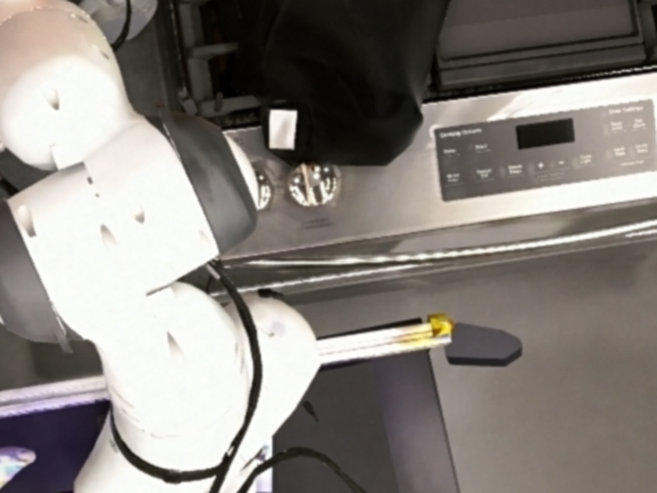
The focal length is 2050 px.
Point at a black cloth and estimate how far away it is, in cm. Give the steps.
Location: (374, 28)
Endpoints: (238, 44), (436, 41)
Size in the image = √((436 − 238)² + (44 − 41)²) = 198 px
Physical size ≈ 20.9 cm
Distance = focal length × physical size ÷ size in the image = 2050 × 20.9 ÷ 198 = 216.4 cm
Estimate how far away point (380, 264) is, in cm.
229.4
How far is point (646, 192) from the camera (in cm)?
221.9
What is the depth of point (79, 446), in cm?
212.2
